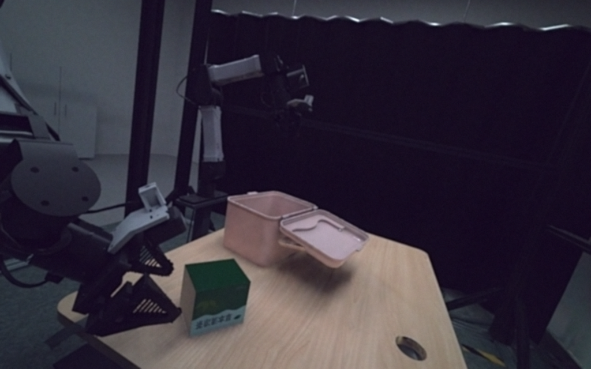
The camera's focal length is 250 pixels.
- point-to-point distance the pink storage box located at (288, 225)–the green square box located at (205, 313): 10.1 in
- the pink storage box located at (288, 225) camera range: 22.5 in
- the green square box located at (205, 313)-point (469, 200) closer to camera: the green square box located at (205, 313)
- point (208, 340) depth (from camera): 14.2 in
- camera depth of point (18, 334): 36.6 in
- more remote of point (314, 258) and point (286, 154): point (286, 154)
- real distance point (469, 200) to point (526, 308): 25.8 in
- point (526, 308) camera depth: 52.7 in
